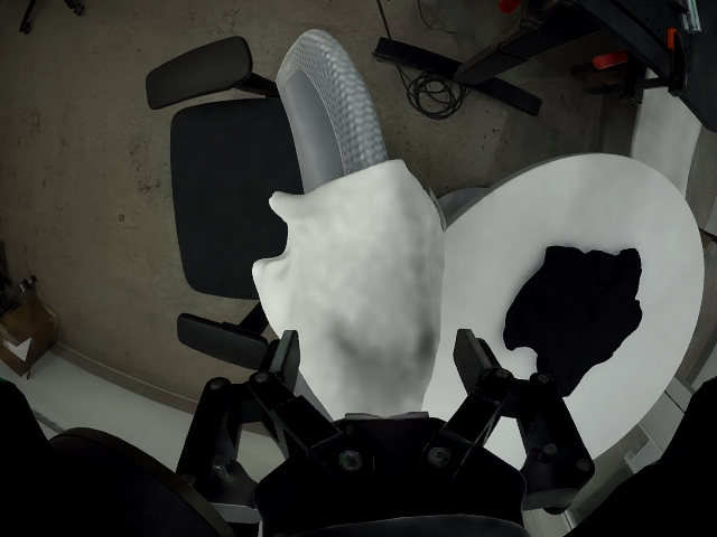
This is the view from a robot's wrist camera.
> Left of the end effector or right of it, where's the black cloth near column 560, row 324? Tell me briefly.
Right, I think.
> Could you work out how far sideways the hand must move to line up with the white cloth near column 323, row 288? Use m. Tell me briefly.
Just about 0.031 m to the left.
> Robot hand: nearer to the point at column 592, row 330 or to the point at column 539, row 289? Tell me briefly.
The point at column 539, row 289 sits closer.
